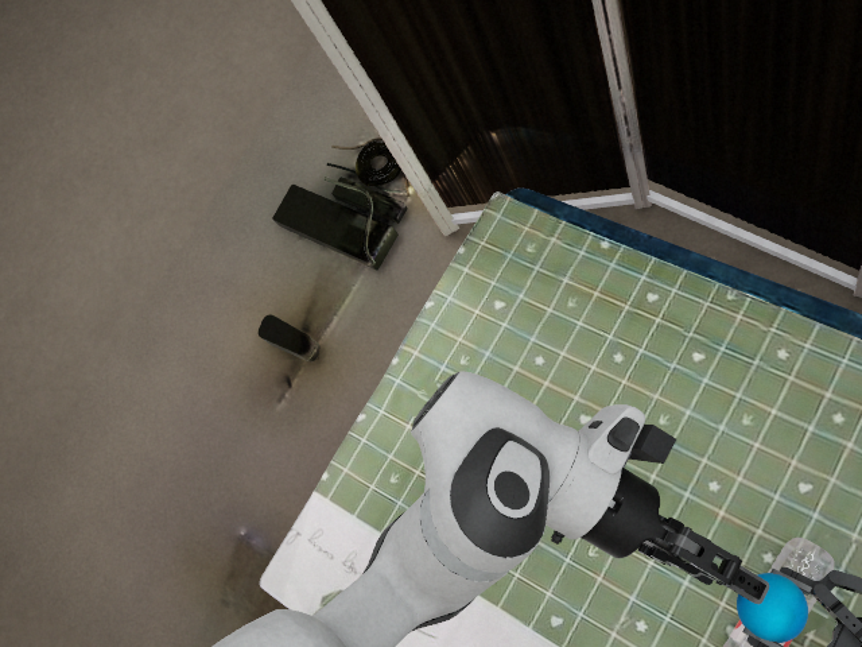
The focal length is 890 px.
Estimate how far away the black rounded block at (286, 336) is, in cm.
236.4
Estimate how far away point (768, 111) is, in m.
1.505
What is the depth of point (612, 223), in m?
1.322
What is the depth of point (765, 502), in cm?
111.3
